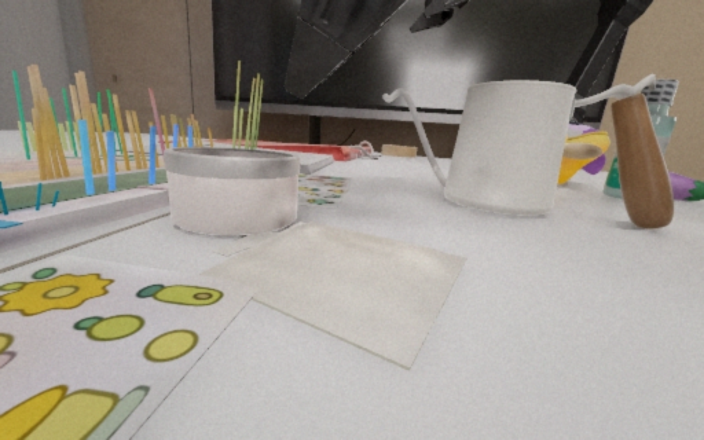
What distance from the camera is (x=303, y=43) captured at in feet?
0.477

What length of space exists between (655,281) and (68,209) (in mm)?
233

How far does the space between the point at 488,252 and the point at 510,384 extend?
8.4 centimetres

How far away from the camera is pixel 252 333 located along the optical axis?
7.1cm

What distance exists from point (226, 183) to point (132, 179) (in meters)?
0.108

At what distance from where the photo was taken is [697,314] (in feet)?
0.316

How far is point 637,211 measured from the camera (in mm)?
201

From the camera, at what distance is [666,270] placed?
0.436 feet

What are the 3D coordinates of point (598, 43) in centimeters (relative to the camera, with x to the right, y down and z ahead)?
(50.2, -36.0, 62.0)

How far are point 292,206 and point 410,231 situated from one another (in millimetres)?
62

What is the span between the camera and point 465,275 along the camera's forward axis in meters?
0.111

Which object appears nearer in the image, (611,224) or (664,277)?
(664,277)

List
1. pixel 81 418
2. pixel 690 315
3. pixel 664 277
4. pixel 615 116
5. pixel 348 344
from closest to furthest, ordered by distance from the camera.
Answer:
pixel 81 418
pixel 348 344
pixel 690 315
pixel 664 277
pixel 615 116

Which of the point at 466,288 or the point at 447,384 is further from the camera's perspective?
the point at 466,288

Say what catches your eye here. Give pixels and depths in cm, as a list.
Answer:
- translucent packet [404,304]: 8.2 cm
- cartoon sticker sheet [322,195]: 22.2 cm
- cylindrical container [528,125]: 20.0 cm

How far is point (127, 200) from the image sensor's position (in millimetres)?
143

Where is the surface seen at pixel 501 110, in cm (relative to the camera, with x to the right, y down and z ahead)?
(10.0, -7.3, 20.5)

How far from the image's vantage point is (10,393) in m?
0.049
